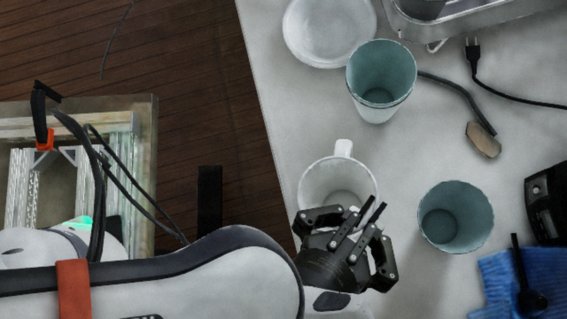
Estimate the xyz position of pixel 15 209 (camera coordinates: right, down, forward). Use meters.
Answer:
(-0.470, 0.088, 0.959)

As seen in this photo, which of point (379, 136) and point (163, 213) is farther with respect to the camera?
point (379, 136)

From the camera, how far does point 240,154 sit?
1774 mm

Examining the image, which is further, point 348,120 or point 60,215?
point 60,215

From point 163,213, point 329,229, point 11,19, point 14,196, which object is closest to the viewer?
point 163,213

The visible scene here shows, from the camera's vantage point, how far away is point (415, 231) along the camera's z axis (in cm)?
77.3

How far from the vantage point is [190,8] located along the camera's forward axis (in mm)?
1911

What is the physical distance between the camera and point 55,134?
3.187 feet

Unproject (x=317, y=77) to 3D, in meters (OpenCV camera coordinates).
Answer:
(0.052, -0.126, 0.840)

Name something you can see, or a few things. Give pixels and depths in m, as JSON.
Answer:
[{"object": "black scoop", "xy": [526, 299], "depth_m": 0.713}, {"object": "pale teal cup", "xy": [372, 76], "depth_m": 0.773}, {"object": "brown block", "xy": [483, 138], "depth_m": 0.780}, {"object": "power cord", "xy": [474, 56], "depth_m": 0.803}]

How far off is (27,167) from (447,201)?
71.1 centimetres

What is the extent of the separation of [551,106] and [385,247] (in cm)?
35.8

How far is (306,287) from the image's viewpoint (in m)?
0.484

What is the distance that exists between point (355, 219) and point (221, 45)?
1.372m

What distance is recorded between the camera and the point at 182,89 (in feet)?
6.064

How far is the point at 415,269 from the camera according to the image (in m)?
0.762

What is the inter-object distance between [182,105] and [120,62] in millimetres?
283

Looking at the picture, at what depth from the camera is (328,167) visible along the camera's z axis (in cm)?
68.2
